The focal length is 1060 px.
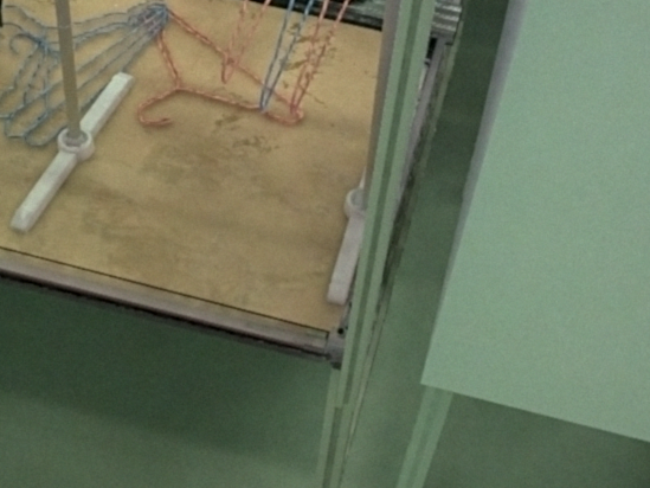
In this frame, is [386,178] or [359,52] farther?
[359,52]

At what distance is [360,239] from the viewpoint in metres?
1.702

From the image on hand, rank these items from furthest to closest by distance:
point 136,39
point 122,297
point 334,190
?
point 136,39 → point 334,190 → point 122,297

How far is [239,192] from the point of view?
1.770 meters

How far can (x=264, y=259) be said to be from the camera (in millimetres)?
1686

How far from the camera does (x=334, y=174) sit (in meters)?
1.810

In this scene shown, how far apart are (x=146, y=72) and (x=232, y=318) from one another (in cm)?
55.1

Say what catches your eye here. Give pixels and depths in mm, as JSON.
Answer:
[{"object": "pink hanger", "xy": [295, 109], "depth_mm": 1381}]

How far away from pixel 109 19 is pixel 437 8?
2.070 ft

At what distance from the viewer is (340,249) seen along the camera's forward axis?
1711mm

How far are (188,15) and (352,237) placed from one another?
0.613 m

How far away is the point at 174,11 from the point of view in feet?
6.685

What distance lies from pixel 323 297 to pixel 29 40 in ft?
2.516

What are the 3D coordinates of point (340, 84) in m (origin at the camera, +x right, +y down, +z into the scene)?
(0.028, -0.290, 1.948)

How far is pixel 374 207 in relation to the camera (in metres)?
1.223

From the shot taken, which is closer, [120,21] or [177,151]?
[177,151]

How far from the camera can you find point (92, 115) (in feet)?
5.997

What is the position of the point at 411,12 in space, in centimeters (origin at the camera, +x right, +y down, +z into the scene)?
(8.2, -21.8, 101.0)
